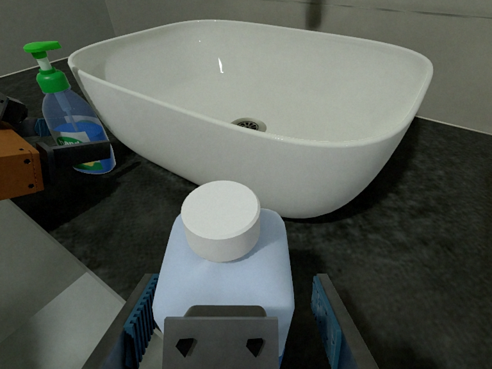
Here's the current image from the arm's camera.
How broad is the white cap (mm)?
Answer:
31 millimeters
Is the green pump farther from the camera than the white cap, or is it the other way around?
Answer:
the green pump
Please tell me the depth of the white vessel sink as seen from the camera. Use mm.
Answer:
449 millimeters
